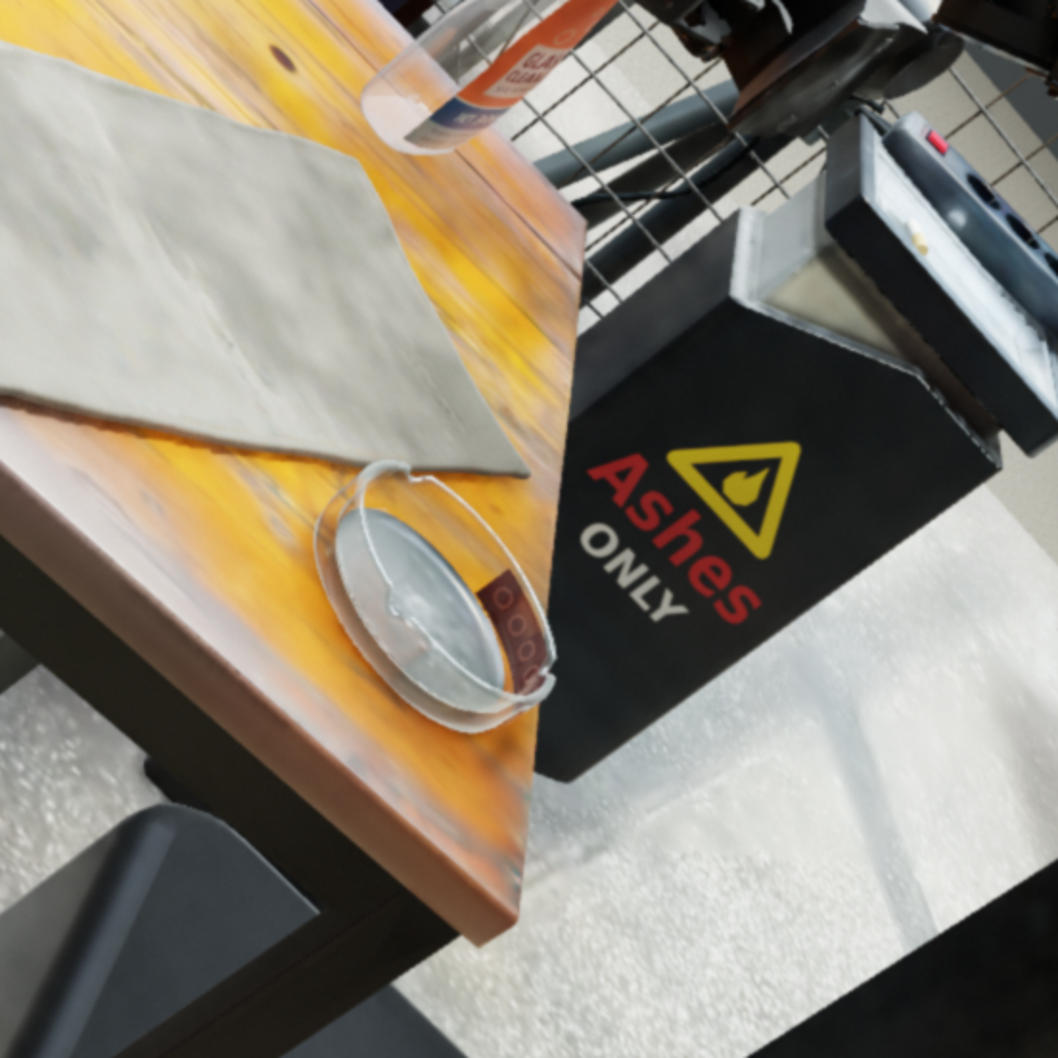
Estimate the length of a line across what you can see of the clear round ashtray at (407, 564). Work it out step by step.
True span ~ 10.6 cm
Edge pixels: (347, 484), (519, 714)
Apparent span = sqrt((519 - 347)**2 + (714 - 484)**2) = 287 px
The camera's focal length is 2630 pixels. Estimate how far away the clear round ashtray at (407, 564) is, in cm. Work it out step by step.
Depth = focal length * true span / apparent span = 2630 * 10.6 / 287 = 97.1 cm
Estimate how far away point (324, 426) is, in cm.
102.9
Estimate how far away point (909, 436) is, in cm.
195.6
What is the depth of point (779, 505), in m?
1.988
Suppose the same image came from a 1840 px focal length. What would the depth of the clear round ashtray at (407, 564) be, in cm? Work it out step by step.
Depth = focal length * true span / apparent span = 1840 * 10.6 / 287 = 68.0 cm
